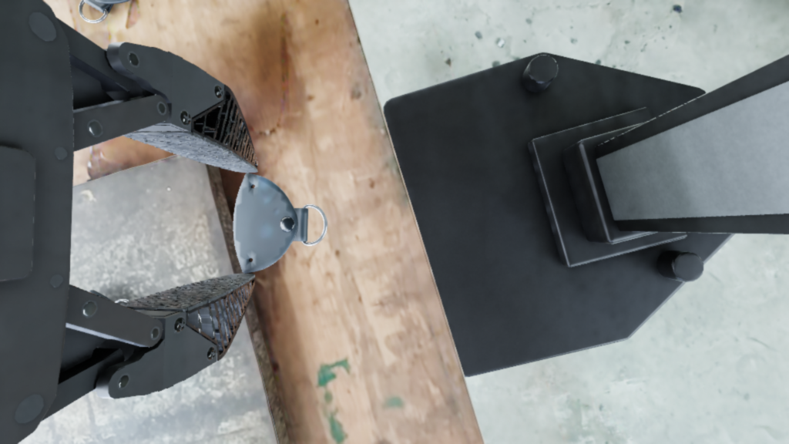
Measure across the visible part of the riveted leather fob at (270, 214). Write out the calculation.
True size ~ 4.5 cm
Opposite edges: (251, 173), (287, 250)
Size in pixels = sqrt((287 - 251)**2 + (250 - 173)**2) = 85 px
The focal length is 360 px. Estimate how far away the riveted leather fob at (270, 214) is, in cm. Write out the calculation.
Depth = focal length * true size / size in pixels = 360 * 4.5 / 85 = 19.1 cm
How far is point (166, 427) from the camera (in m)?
0.230
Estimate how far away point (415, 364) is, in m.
0.231
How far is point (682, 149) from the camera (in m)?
0.400
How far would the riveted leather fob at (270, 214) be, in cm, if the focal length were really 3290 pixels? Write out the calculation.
Depth = focal length * true size / size in pixels = 3290 * 4.5 / 85 = 174.2 cm
